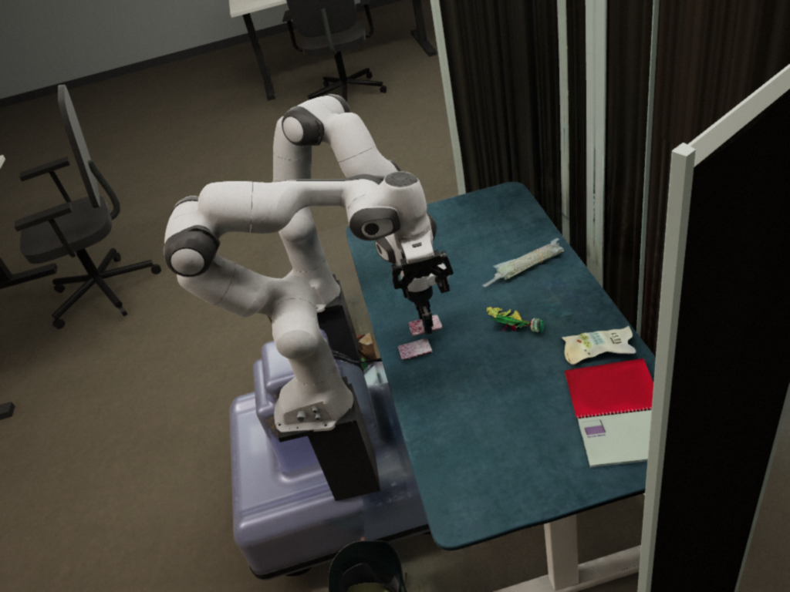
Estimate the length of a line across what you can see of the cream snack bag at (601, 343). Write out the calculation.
Physical span: about 17.1 cm
Edges: (564, 351), (628, 339)
Apparent span = sqrt((628 - 564)^2 + (351 - 339)^2) = 65 px
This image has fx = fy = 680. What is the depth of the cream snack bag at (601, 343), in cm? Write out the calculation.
Distance = focal length * physical span / apparent span = 680 * 17.1 / 65 = 178.9 cm
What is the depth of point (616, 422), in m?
1.66
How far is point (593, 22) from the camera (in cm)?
181.3
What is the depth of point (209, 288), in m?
1.53
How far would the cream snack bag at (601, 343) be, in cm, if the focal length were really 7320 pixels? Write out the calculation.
Distance = focal length * physical span / apparent span = 7320 * 17.1 / 65 = 1925.7 cm
